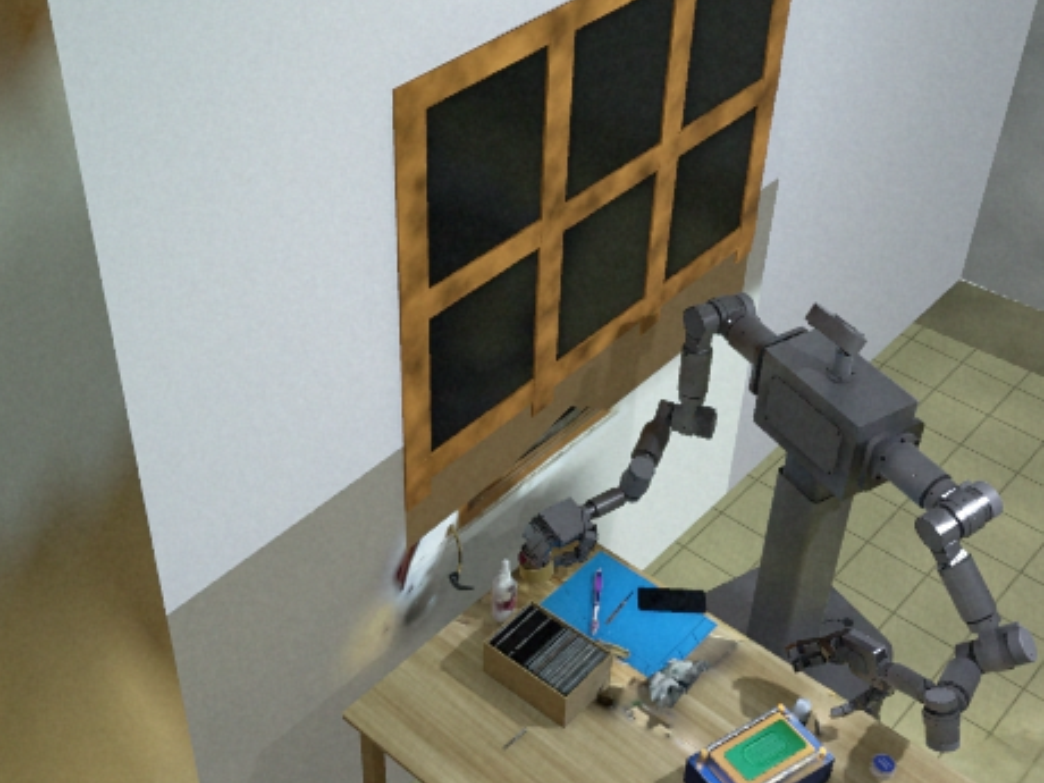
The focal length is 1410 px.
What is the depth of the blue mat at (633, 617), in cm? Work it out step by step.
Actual span ≈ 34.0 cm
Opposite edges: (571, 576), (687, 653)
Apparent span = √((687 - 571)² + (653 - 576)²) = 139 px
Depth = focal length × actual span / apparent span = 1410 × 34.0 / 139 = 344.9 cm
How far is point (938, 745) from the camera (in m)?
2.762
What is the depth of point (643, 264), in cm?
361.9
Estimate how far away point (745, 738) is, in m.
2.932
